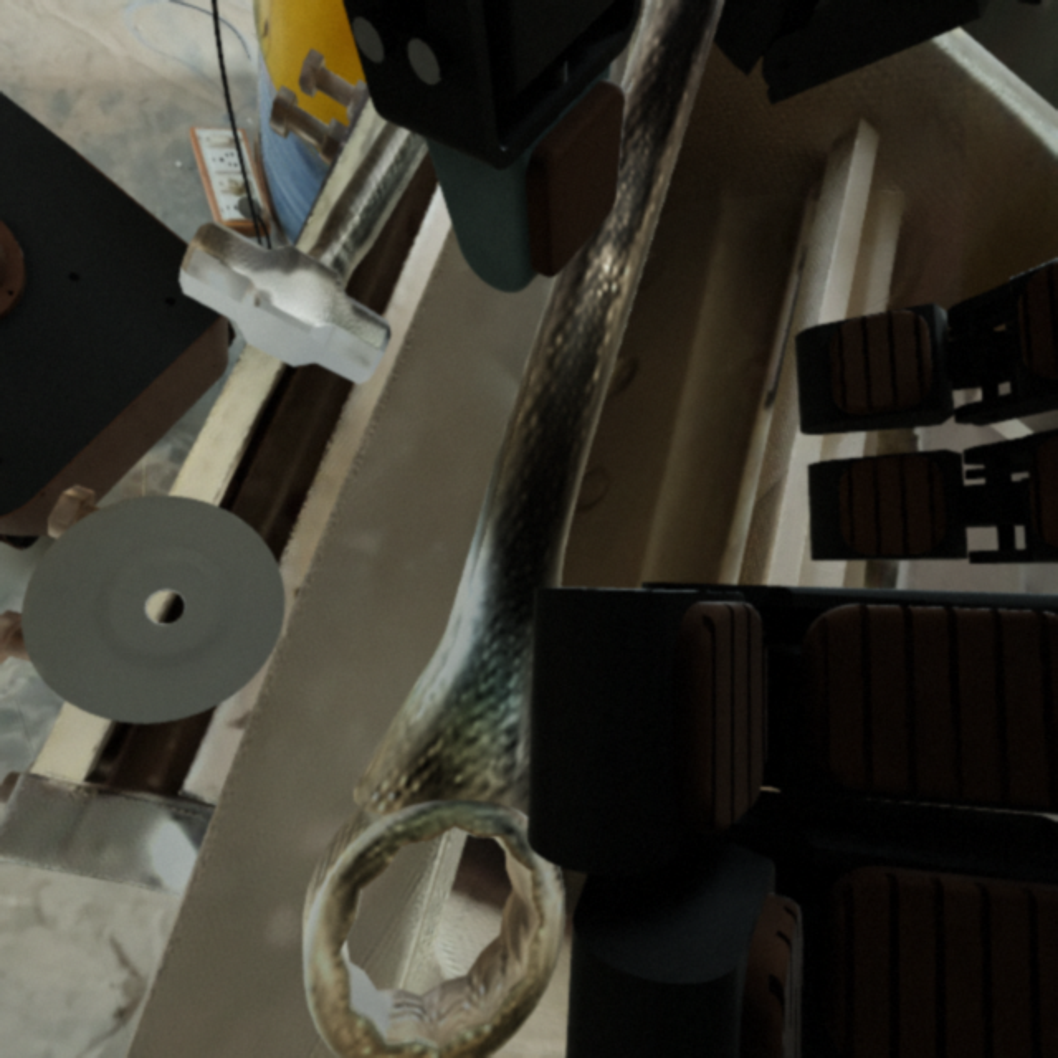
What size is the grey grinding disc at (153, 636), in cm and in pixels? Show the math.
Physical size ~ 10.6 cm
Edge pixels: (153, 495), (153, 722)
Size in the image = 722 - 495 = 227 px
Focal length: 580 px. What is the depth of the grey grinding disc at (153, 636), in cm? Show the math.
Distance = focal length * physical size / size in the image = 580 * 10.6 / 227 = 27.1 cm
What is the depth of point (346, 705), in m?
0.173
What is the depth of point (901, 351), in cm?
10.4
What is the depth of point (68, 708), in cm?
26.0
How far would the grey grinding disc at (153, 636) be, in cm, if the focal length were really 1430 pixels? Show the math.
Distance = focal length * physical size / size in the image = 1430 * 10.6 / 227 = 66.8 cm
